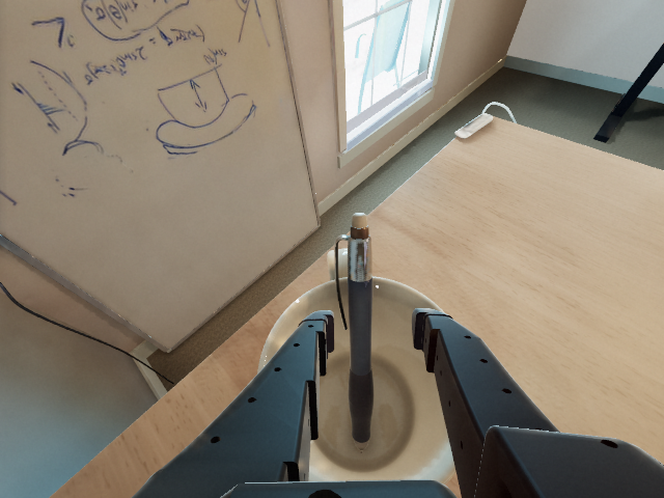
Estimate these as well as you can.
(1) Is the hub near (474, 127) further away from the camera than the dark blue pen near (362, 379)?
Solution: yes
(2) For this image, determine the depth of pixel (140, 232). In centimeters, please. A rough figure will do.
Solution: 81cm
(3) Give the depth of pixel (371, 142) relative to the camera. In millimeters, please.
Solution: 1503mm
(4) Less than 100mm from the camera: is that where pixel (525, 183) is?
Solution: no
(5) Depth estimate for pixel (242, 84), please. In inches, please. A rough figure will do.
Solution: 32in
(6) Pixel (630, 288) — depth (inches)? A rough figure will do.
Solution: 9in
